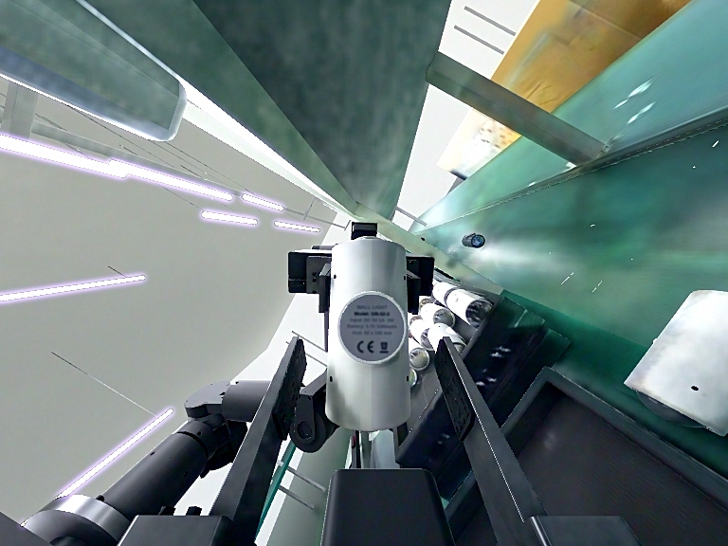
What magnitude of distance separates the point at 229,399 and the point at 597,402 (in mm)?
542

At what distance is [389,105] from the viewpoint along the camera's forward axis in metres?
0.376

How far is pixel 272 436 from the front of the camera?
9.2 cm

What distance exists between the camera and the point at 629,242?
31.1 cm

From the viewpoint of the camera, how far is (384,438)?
2.326ft

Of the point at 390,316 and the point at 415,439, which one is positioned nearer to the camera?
the point at 390,316

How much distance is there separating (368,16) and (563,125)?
52.6 cm

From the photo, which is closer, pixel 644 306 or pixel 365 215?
pixel 644 306

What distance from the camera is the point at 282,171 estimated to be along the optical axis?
540mm

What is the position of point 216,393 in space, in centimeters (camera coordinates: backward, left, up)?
(-45.2, 31.5, -25.9)

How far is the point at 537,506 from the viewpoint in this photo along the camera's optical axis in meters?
0.067

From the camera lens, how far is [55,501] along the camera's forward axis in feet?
0.852

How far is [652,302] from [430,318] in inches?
12.17

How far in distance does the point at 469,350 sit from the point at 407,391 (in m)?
0.265

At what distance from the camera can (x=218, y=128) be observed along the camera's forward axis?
1.777 ft

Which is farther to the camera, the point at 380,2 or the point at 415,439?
the point at 415,439

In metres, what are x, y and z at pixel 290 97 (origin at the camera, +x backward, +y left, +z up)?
(-0.160, 0.056, 0.134)
